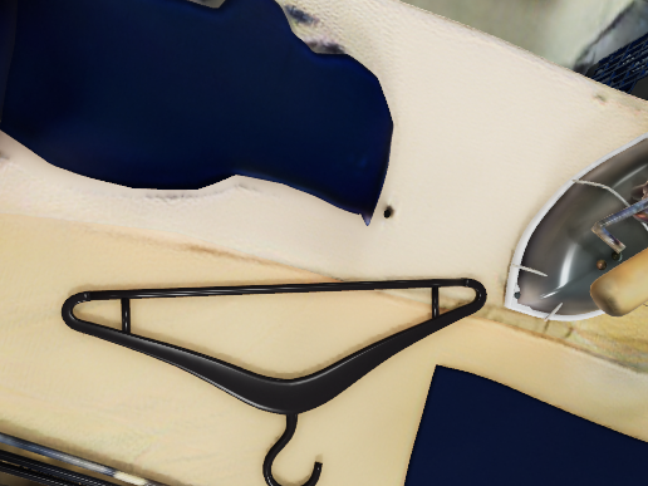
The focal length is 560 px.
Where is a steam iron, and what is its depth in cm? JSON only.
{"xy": [598, 258], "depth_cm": 48.6}
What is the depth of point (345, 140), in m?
0.489
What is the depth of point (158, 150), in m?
0.473
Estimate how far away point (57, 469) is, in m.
0.436
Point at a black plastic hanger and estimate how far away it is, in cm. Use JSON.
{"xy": [285, 391], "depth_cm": 47.5}
